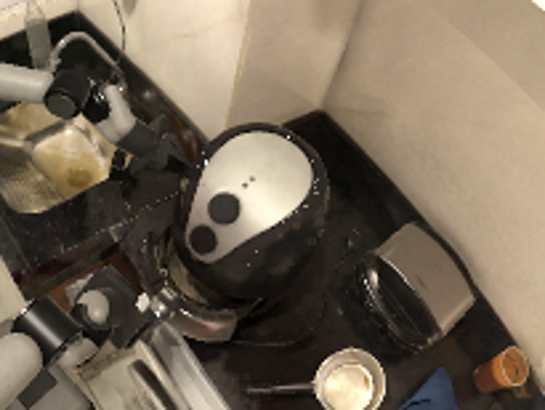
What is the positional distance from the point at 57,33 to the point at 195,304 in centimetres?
94.0

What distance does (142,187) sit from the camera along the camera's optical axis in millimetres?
1027

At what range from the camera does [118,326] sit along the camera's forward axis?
0.60 m

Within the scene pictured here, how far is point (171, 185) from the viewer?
1050 millimetres

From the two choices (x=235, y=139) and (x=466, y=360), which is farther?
(x=466, y=360)

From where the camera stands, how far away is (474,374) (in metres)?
0.96

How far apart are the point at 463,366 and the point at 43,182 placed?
116.3 cm

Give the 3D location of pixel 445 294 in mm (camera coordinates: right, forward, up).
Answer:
(364, 927, -166)

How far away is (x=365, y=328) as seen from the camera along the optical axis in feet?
3.12

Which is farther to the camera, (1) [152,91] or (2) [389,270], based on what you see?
(1) [152,91]

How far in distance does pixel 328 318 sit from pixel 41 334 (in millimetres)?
635

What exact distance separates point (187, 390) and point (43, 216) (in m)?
0.48

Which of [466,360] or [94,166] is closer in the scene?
[466,360]

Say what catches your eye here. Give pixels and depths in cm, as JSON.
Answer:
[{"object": "metal saucepan", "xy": [357, 374], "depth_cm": 86.2}]

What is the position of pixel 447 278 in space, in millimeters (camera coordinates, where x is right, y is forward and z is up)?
(374, 946, -136)

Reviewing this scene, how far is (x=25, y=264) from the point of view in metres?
0.84

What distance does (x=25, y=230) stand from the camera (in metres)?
0.90

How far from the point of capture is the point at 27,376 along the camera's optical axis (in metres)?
0.39
